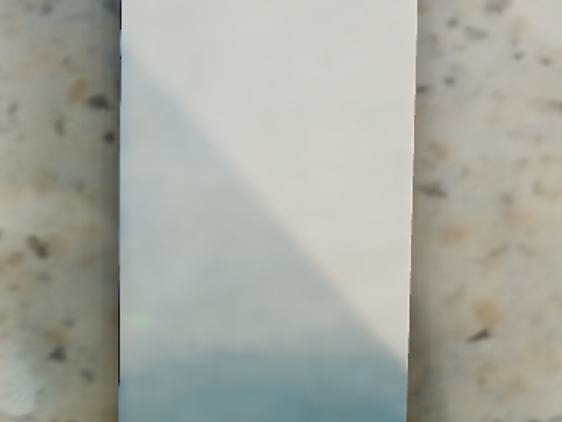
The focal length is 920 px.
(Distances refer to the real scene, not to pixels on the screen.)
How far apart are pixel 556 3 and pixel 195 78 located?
5.3 centimetres

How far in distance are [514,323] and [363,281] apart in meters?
0.04

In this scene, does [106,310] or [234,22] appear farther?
[106,310]

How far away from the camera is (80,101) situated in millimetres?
122

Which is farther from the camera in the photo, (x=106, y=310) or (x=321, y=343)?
(x=106, y=310)

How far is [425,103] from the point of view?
0.408 feet

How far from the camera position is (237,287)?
10.1 centimetres

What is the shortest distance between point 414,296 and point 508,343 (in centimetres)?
1.4

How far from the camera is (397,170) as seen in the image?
0.10m

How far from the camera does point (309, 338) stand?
0.333ft

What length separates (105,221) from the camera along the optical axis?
0.406ft

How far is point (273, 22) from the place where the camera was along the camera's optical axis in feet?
0.32

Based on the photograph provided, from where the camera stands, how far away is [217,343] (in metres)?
0.10

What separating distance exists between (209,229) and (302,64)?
0.02 metres

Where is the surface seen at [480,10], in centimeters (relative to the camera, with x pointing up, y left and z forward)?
(2.6, -2.6, 12.4)

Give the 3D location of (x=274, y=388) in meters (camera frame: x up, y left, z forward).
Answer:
(-0.019, 0.001, 0.102)
